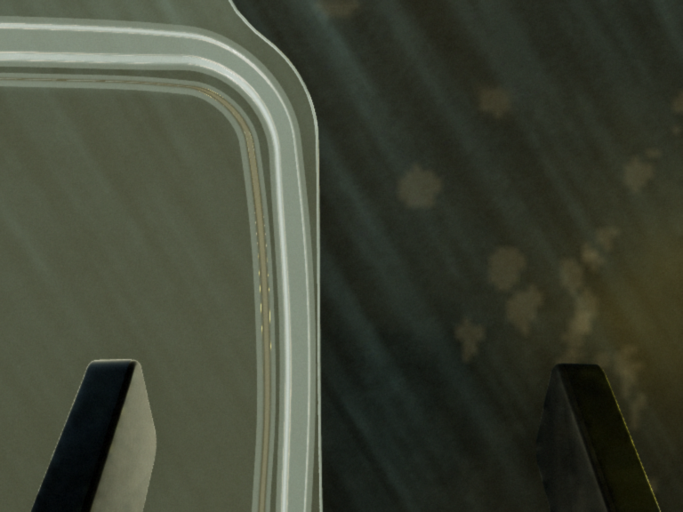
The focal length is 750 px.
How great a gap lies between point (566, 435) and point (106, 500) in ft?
0.206

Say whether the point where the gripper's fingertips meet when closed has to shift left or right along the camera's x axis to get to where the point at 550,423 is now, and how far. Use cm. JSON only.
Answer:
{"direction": "right", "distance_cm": 3.1}

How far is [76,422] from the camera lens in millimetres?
100

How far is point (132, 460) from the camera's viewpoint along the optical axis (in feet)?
0.354

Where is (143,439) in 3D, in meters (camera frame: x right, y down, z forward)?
(-0.030, 0.028, 0.114)

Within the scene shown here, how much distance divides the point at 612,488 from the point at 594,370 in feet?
0.066

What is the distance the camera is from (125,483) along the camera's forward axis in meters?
0.105

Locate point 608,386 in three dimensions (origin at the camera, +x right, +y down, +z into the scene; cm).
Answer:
(3.8, 1.8, 10.5)

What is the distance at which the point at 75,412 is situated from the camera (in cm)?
10.1

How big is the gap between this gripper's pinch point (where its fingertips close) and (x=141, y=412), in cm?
3.2

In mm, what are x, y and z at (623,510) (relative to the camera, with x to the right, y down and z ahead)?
(34, 30, 89)

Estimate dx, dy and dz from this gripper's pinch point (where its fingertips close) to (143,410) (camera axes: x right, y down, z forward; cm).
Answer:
(-3.1, 0.4, -0.6)

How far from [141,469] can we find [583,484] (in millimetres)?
64

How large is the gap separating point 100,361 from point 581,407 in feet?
0.226

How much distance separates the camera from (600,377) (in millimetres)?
106

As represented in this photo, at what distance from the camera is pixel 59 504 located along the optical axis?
0.295 feet

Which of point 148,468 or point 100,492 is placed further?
point 148,468

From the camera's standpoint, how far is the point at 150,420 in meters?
0.118

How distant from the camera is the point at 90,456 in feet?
0.314

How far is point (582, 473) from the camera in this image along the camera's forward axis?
98 millimetres
